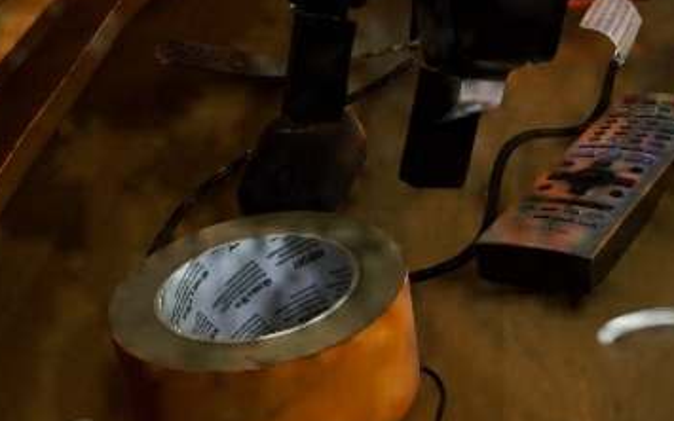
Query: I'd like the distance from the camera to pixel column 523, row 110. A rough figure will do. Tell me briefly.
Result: Maybe 0.74 metres.
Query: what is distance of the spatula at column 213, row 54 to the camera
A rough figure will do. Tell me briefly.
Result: About 0.84 metres from the camera.
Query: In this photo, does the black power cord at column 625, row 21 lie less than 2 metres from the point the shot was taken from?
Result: Yes
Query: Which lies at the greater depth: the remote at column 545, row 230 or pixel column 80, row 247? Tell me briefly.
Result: The more distant is pixel column 80, row 247.
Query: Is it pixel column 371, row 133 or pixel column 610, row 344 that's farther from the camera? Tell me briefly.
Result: That would be pixel column 371, row 133.
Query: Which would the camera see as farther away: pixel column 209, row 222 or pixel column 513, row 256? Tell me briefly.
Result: That's pixel column 209, row 222.
